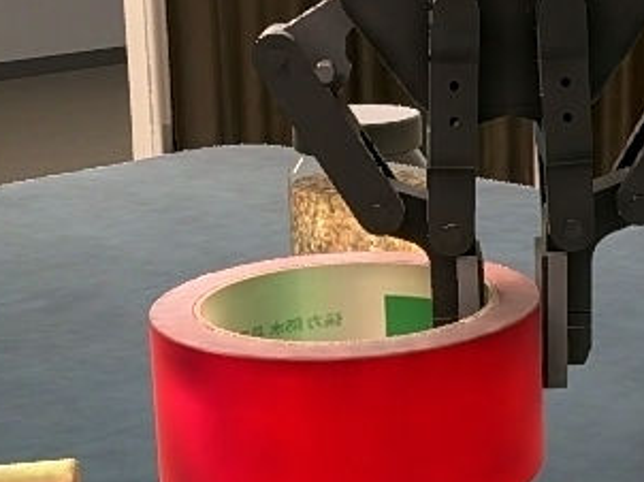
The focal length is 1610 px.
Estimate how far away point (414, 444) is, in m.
0.38
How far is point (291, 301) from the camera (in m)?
0.46
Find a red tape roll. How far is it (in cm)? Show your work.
Pixel: (293, 453)
Opposite edges: (153, 400), (543, 391)
Size in pixels = √((543 - 153)² + (400 - 391)²) = 390 px
Actual size ≈ 9.8 cm
Distance = focal length × actual size / size in pixels = 1610 × 9.8 / 390 = 40.5 cm
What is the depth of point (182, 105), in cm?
162.1
